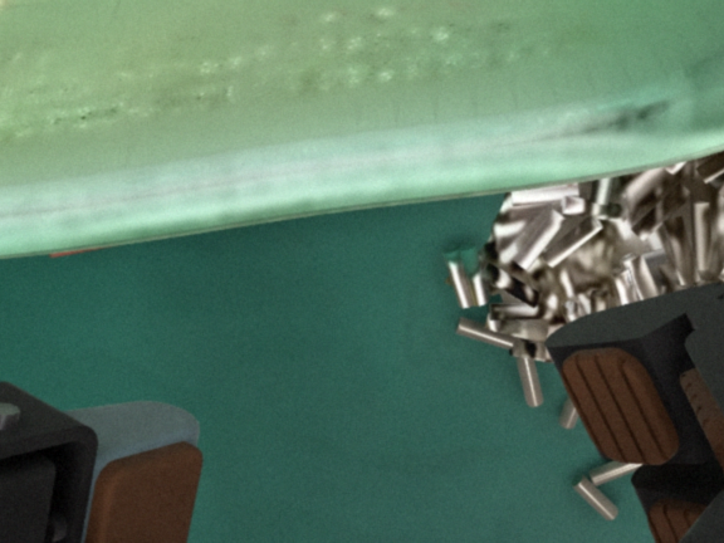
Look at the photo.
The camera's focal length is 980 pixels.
Input: Which would the camera see as farther away: the spot at pixel (181, 239) or the spot at pixel (179, 416)? Answer in JSON.
Output: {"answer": "spot at pixel (181, 239)"}
Input: Which would the camera see as farther away: the spot at pixel (189, 425) or the spot at pixel (317, 401)? Answer in JSON.
Output: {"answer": "spot at pixel (317, 401)"}
Input: Which would the camera see as farther away: the spot at pixel (191, 204) or the spot at pixel (240, 356)? Answer in JSON.
Output: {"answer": "spot at pixel (240, 356)"}
Input: Distance of the silver metal cylinder located at (475, 333) from the lens (cm)? Answer in JSON.
Output: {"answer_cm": 27.3}
Input: please estimate depth for the spot at pixel (562, 524)
Measure in cm. Answer in JSON.
Output: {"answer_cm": 30.5}
